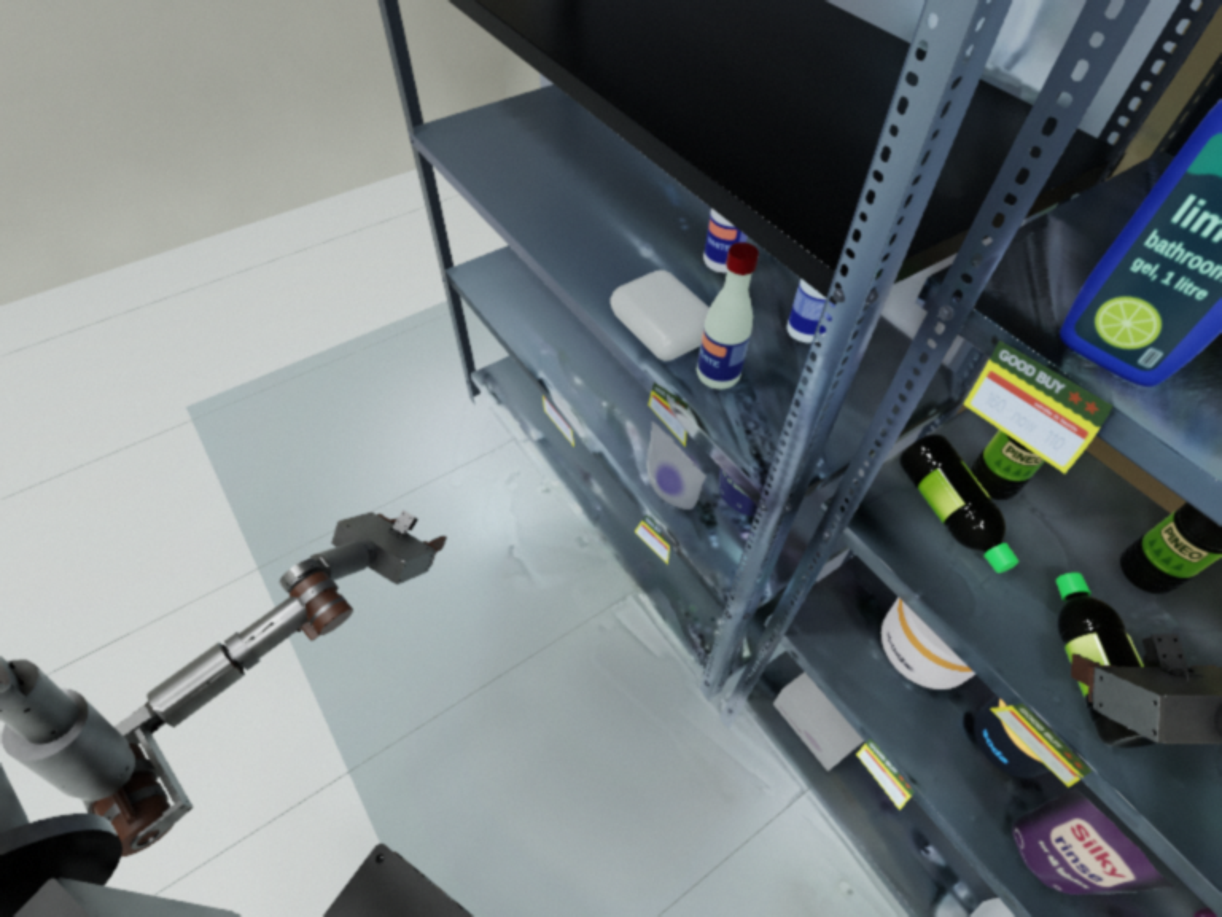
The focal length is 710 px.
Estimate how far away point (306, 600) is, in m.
0.983
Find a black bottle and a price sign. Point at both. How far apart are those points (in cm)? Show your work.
Black bottle: at (984, 524), depth: about 87.1 cm
Price sign: at (1071, 416), depth: about 57.9 cm
Gap across the image: about 14.2 cm
Depth gap = 87.1 - 57.9 = 29.2 cm
Distance = sqrt(gap across the image^2 + depth gap^2) = sqrt(14.2^2 + 29.2^2) = 32.5 cm
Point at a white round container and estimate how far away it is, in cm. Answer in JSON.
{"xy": [917, 655], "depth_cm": 113.5}
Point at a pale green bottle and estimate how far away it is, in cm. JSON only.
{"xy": [716, 344], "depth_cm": 100.6}
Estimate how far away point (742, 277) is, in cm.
92.7
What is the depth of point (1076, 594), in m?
0.838
